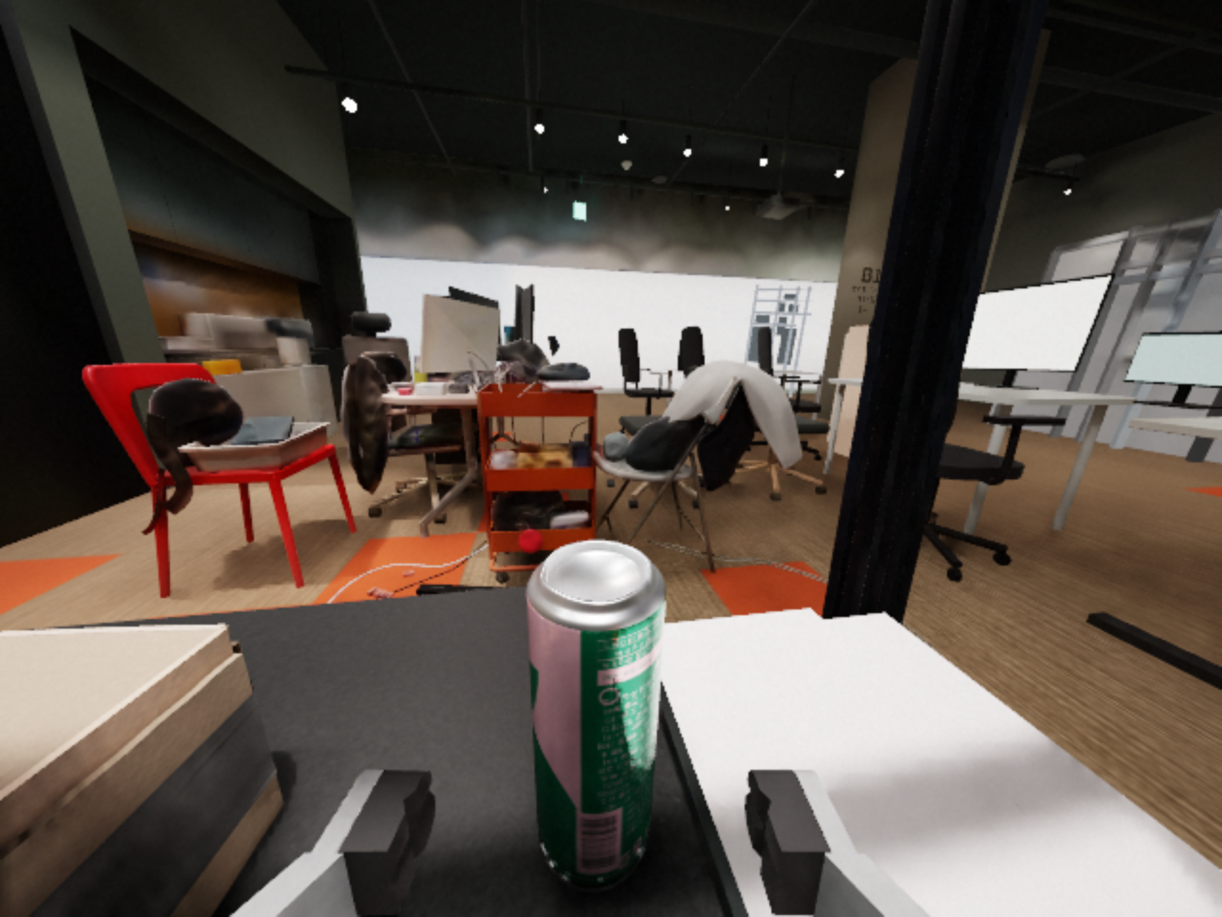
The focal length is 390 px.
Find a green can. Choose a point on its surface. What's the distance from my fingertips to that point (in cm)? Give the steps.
Where the fingertips would meet: pixel (590, 781), depth ≈ 9.4 cm
Green can: pixel (569, 635), depth ≈ 12.3 cm
Ahead = object depth − fingertip depth = 12.3 − 9.4 = 2.9 cm
Right of the fingertips ≈ -0.8 cm
Down from the fingertips ≈ -2.3 cm
Distance = √(ahead² + right² + down²) = √(2.9² + (-0.8)² + (-2.3)²) = 3.8 cm
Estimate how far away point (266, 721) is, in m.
0.22
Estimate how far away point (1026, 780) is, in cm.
20.7
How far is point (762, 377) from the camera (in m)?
1.60
